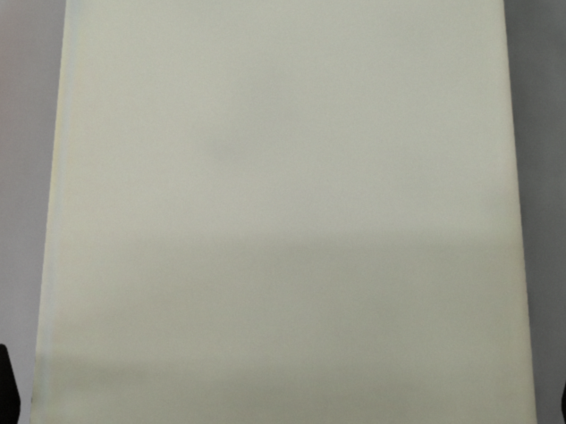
At what distance from the camera does the spot at pixel (56, 57) appear? [cm] -> 21.3 centimetres.
Please report the distance between the lens and the spot at pixel (400, 267). [cm] -> 11.2 centimetres.
Please tell me the depth of the spot at pixel (253, 405) as seen from the camera. [cm] -> 10.7 centimetres.
Along the viewing direction, how far away is the spot at pixel (199, 278)? [cm] -> 11.2 centimetres.
distance camera the spot at pixel (447, 143)
[cm] -> 11.7 centimetres.
